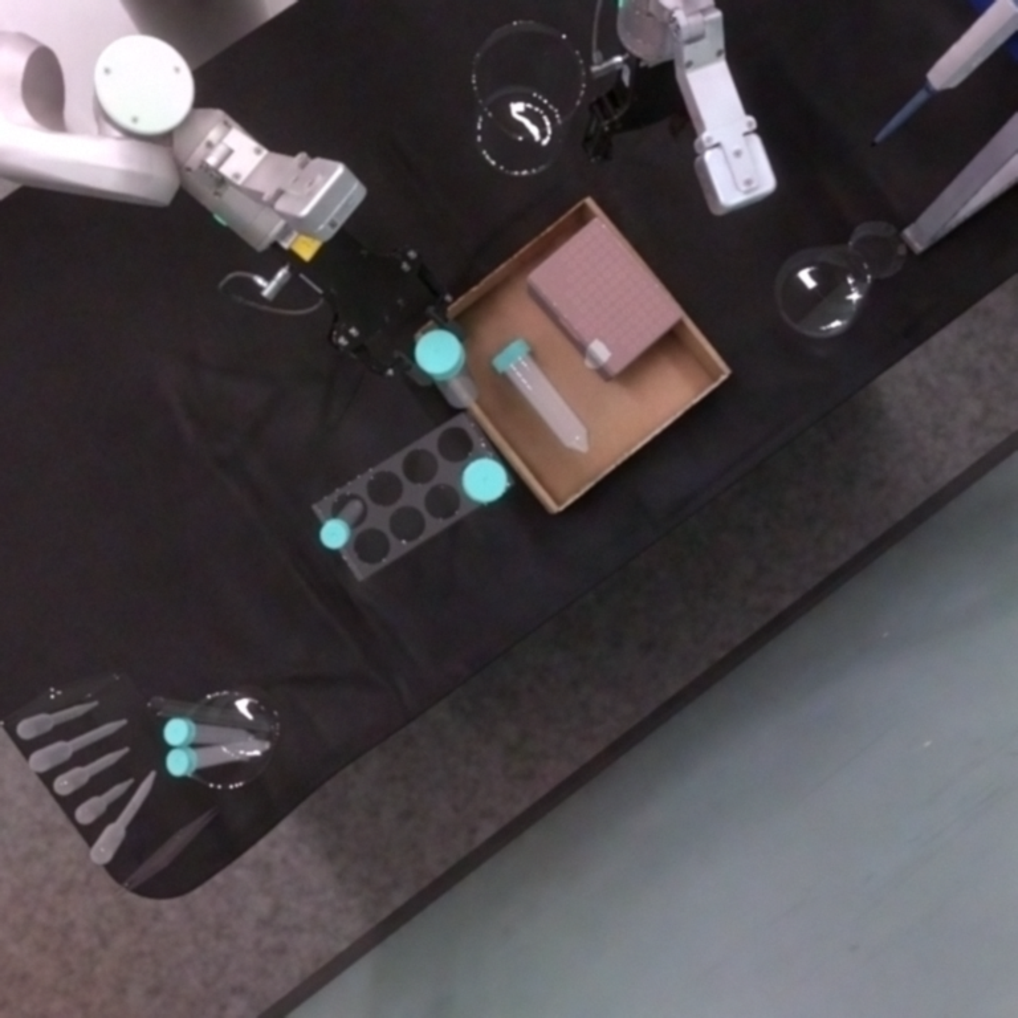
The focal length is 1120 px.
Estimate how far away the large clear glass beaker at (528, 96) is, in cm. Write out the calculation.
Real size ≈ 13.7 cm
Opposite edges: (528, 21), (528, 176)
Apparent size = 176 - 21 = 155 px
Distance = focal length · real size / apparent size = 1120 · 13.7 / 155 = 99.0 cm
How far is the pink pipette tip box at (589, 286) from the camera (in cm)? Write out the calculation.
Real size ≈ 11.6 cm
Opposite edges: (557, 250), (645, 351)
Apparent size = √((645 - 557)² + (351 - 250)²) = 134 px
Distance = focal length · real size / apparent size = 1120 · 11.6 / 134 = 97.0 cm
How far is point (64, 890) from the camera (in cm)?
168.5
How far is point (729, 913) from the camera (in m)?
0.922
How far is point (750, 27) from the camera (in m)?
1.055
